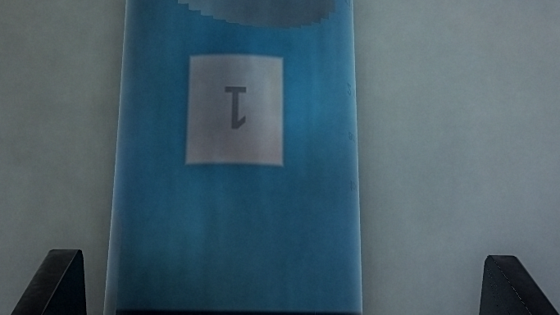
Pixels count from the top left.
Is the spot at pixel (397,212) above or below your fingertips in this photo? Above
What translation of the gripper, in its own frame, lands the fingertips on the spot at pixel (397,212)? Right 34 mm, down 10 mm, forward 44 mm
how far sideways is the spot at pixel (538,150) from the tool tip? Right 78 mm
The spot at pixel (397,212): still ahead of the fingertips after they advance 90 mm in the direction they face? No
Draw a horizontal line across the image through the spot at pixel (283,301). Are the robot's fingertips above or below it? Above
